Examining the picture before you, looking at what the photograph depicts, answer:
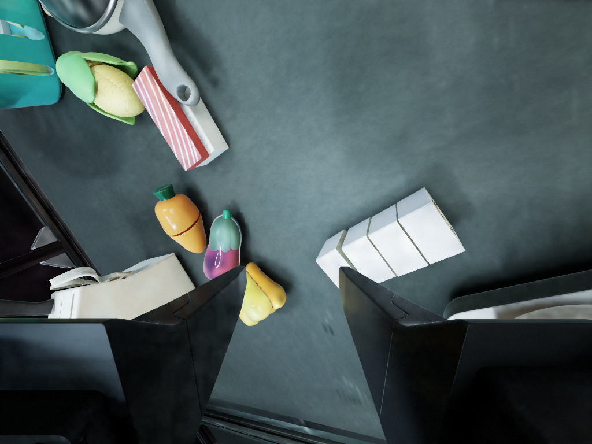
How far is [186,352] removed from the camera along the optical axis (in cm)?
6.1

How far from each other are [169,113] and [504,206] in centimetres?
25.7

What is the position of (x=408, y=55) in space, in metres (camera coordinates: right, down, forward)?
(0.070, -0.104, 0.139)

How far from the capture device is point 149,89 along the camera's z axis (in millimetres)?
178

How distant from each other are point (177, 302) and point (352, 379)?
28.6cm

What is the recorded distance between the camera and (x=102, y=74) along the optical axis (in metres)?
0.188

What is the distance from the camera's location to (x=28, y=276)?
0.356m

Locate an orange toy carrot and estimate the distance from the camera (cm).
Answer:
(180,217), 22.5 cm

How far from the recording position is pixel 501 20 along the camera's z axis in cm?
12.0

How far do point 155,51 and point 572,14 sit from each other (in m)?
0.244

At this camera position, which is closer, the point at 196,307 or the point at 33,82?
the point at 196,307

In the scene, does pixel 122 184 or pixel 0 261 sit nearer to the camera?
pixel 122 184

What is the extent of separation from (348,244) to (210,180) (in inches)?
6.25

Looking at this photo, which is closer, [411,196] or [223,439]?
[411,196]

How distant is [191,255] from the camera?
11.64 inches

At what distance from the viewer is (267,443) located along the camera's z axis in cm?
39.4

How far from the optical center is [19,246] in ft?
1.163

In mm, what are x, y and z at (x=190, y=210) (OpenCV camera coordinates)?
(-110, -12, 233)

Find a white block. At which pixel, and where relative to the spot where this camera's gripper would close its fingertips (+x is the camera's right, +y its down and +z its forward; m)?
[418,213], offset (0.077, -0.033, 0.025)

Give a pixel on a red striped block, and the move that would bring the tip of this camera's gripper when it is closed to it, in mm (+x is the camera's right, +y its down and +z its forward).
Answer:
(148, 85), offset (-115, -135, 64)

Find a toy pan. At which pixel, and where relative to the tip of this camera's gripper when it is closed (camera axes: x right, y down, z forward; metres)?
[153, 40], offset (-0.101, -0.158, 0.048)
